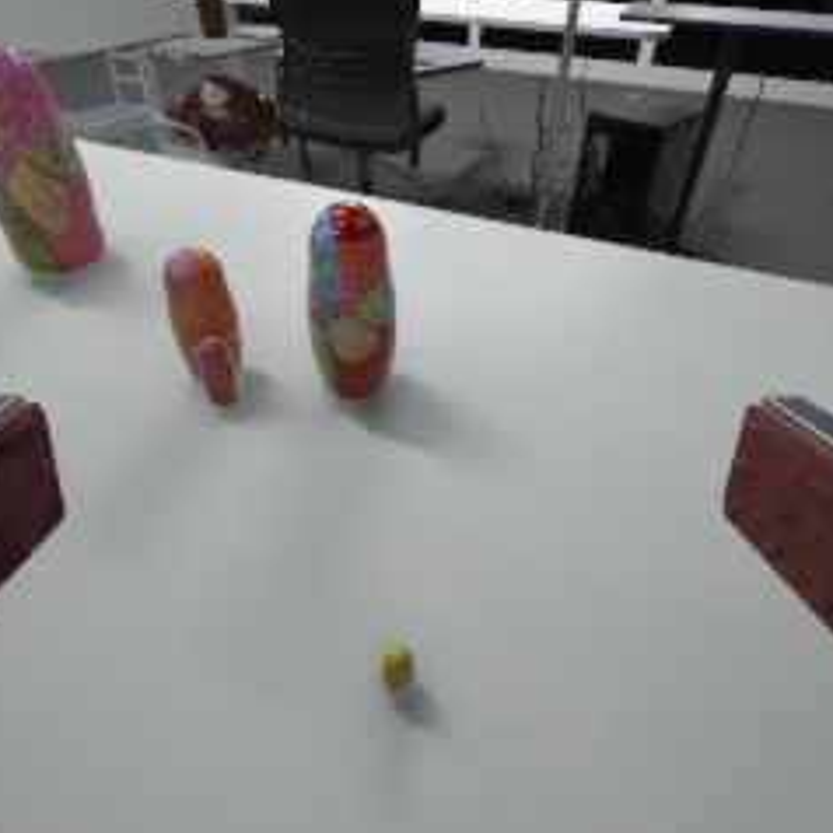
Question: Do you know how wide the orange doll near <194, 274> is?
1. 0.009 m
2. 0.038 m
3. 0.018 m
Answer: 2

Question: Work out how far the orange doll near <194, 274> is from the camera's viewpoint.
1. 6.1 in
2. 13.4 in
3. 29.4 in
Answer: 2

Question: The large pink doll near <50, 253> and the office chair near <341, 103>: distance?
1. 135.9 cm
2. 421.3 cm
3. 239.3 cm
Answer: 1

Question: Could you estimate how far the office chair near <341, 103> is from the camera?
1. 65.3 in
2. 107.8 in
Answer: 1

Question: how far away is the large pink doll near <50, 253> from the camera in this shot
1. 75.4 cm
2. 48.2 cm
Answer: 2

